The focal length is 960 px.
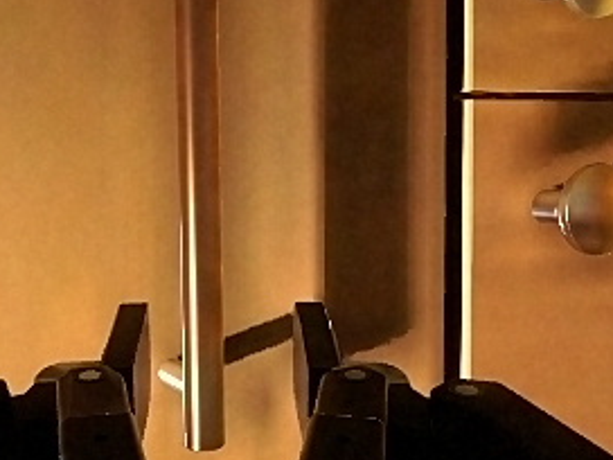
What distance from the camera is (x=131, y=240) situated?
10.66 inches

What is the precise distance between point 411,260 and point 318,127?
0.055 meters

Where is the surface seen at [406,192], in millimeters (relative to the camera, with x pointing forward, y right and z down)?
(316, 32, -12)

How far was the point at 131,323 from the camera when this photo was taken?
0.640 ft

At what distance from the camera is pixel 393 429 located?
16.5 cm

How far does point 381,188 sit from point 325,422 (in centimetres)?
17.3

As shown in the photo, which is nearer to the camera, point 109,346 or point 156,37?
point 109,346

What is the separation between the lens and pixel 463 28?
1.072 feet

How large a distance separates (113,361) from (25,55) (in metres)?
0.112

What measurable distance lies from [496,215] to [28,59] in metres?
0.165

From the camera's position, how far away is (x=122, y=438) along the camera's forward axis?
5.42 inches

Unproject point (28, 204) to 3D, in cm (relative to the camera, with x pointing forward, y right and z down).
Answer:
(25.6, -7.6, -0.7)

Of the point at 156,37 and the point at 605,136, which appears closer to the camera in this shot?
the point at 156,37

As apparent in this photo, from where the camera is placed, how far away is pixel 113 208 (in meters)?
0.268

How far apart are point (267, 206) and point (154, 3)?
0.224 ft

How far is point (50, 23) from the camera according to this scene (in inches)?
10.07

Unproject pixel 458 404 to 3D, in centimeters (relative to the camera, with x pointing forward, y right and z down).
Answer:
(16.0, 2.5, 2.9)

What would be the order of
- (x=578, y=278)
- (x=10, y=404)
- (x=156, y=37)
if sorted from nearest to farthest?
(x=10, y=404) < (x=156, y=37) < (x=578, y=278)

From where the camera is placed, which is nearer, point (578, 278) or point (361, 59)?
point (361, 59)

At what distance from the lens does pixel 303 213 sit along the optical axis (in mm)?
297

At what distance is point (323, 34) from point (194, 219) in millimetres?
82

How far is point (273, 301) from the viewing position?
294mm

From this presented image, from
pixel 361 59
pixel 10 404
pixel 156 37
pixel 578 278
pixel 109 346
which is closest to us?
pixel 10 404
